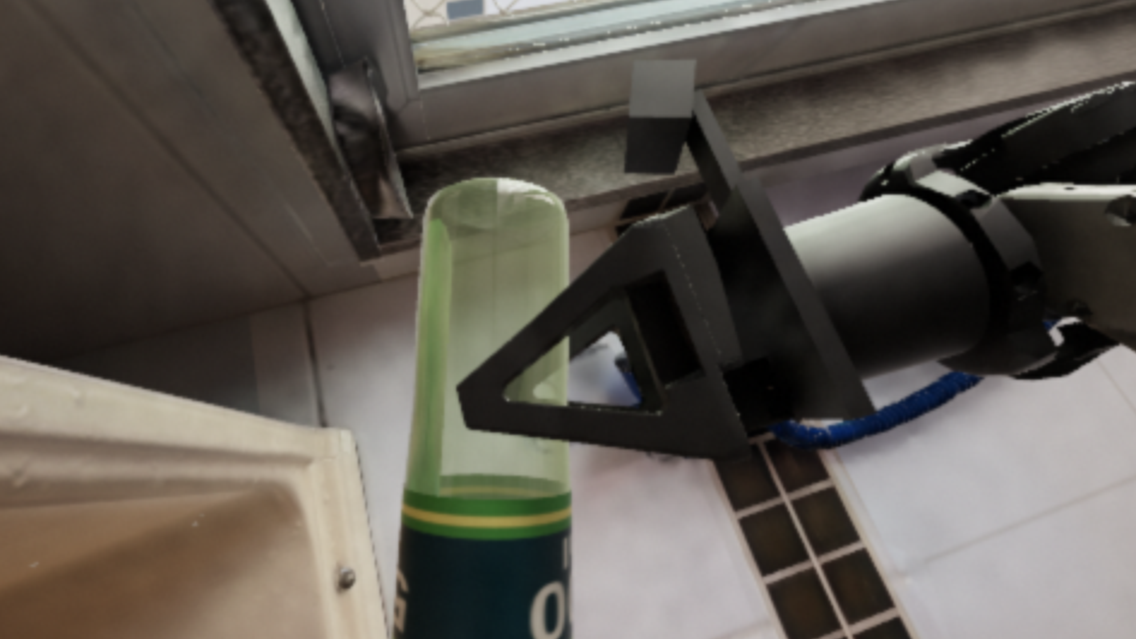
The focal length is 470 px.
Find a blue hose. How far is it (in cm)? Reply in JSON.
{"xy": [911, 404], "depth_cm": 39.0}
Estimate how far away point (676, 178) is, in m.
0.384
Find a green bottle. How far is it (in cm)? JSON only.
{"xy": [505, 580], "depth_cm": 13.6}
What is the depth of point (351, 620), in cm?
31.4
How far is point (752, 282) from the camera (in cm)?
13.8
